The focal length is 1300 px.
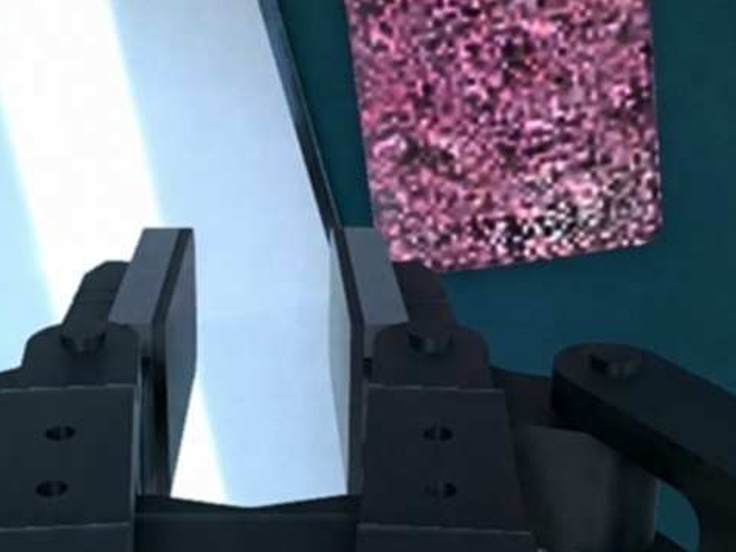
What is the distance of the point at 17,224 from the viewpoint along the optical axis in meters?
0.251

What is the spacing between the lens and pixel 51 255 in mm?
254

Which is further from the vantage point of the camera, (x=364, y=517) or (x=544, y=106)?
(x=544, y=106)

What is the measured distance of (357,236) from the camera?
173mm

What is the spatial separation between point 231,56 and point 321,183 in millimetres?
30

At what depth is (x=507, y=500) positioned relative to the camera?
0.099m

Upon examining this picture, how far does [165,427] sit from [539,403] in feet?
0.140

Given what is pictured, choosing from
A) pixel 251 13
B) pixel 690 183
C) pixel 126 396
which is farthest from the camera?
pixel 690 183

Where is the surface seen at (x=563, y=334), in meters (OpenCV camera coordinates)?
(0.041, 0.012, 0.274)

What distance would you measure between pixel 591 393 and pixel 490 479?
2.9 centimetres

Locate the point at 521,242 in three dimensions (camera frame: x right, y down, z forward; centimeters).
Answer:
(3.1, -0.7, 26.2)

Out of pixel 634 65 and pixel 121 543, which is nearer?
pixel 121 543

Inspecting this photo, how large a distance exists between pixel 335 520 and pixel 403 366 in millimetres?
29

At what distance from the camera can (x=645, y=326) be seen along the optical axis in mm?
274

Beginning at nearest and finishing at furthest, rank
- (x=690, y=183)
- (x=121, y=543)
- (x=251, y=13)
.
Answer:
(x=121, y=543), (x=251, y=13), (x=690, y=183)

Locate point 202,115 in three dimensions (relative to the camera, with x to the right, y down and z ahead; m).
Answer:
(-0.032, -0.031, 0.246)

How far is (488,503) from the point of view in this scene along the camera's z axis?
0.322 feet

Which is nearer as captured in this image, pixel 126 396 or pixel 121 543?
pixel 121 543

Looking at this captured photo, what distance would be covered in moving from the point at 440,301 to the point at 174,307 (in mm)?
33

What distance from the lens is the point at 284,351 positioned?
0.265 meters

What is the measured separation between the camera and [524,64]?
24.9 centimetres

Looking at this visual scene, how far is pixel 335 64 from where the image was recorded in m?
0.250
